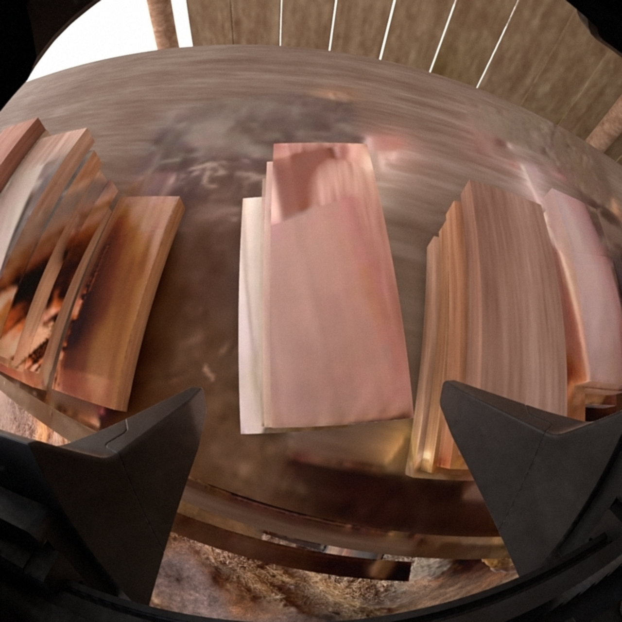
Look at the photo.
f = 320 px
Query: how far is the hand from the orange-brown plank seen at (x=116, y=264) at the finger tips
I need it in centimetres.
Result: roughly 23.6 centimeters
Query: camera image wise should i go up or down to be aiming at the spot at (x=9, y=173)
Result: up
Query: Along the approach axis only, how far from the fingertips to the spot at (x=9, y=173), in centimetres?
Result: roughly 13.3 centimeters
Query: Closer to the jaws, the spot at (x=258, y=414) or is it the spot at (x=593, y=344)?
Result: the spot at (x=258, y=414)
